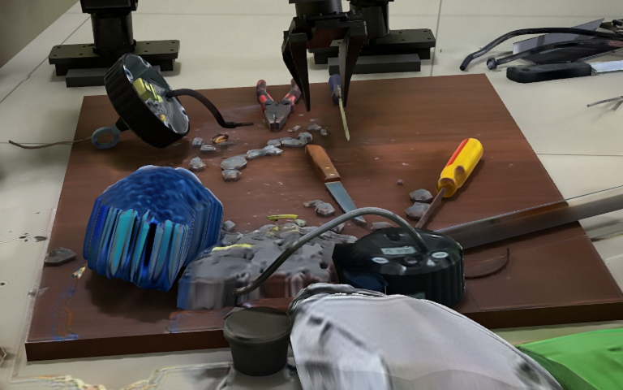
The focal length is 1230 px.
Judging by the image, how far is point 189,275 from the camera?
1218 millimetres

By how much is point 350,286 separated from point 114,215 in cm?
25.0

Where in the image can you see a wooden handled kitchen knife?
(320,166)

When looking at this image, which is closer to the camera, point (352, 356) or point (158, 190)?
point (352, 356)

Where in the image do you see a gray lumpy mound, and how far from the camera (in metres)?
(211, 278), 1.211 metres

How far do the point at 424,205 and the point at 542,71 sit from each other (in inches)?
21.03

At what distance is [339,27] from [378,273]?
39.7 centimetres

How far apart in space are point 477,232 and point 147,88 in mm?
492

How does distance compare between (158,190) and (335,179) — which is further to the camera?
(335,179)

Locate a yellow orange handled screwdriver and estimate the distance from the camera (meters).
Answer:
(469, 157), 1.456 meters

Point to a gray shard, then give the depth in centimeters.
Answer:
(58, 258), 128.8 centimeters

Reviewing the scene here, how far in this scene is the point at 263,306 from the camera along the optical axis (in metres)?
1.149

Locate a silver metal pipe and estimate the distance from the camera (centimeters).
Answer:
(544, 214), 131.5 centimeters

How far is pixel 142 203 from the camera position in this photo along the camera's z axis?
123.3 cm

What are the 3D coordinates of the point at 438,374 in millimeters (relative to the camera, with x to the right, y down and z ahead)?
(104, 147, 1009)

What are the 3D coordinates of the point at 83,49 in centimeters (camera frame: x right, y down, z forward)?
(-35.7, -22.8, 192.0)

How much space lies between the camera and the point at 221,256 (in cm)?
126.0

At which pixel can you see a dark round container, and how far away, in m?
(260,353), 1.103 m

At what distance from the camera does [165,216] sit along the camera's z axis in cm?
122.1

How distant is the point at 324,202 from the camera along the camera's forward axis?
140.2 cm

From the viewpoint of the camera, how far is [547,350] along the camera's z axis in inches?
44.46

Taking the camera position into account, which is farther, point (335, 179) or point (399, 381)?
point (335, 179)

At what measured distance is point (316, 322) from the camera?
109.8cm
